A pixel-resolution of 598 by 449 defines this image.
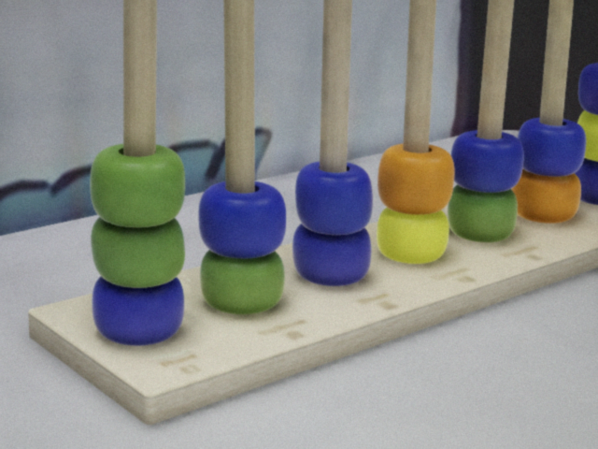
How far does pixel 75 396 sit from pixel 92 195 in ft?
0.19

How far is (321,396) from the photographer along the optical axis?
1.088ft

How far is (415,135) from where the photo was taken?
40.2cm

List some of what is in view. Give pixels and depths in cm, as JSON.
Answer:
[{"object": "blue bead", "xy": [562, 155], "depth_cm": 45.0}, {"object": "orange bead", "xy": [423, 177], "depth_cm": 39.8}, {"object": "green bead", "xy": [218, 276], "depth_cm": 35.5}]

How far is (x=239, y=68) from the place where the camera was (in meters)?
0.34

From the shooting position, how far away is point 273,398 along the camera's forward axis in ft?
1.08

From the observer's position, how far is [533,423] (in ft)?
1.05

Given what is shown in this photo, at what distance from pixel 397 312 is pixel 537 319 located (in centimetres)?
5.8

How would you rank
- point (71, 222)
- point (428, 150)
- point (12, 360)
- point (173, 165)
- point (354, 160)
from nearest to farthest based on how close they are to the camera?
point (173, 165)
point (12, 360)
point (428, 150)
point (71, 222)
point (354, 160)

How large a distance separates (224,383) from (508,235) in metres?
0.16

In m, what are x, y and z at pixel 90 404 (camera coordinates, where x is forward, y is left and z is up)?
(0.321, 0.061, -0.052)

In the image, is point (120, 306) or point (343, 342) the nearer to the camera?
point (120, 306)

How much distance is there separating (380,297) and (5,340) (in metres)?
0.13

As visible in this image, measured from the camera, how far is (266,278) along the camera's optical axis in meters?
0.36

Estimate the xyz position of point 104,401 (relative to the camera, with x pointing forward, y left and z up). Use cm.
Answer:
(32.3, 5.7, -5.2)

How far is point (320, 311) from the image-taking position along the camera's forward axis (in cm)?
36.7

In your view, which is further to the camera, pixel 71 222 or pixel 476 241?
pixel 71 222

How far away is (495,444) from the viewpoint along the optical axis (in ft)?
1.01
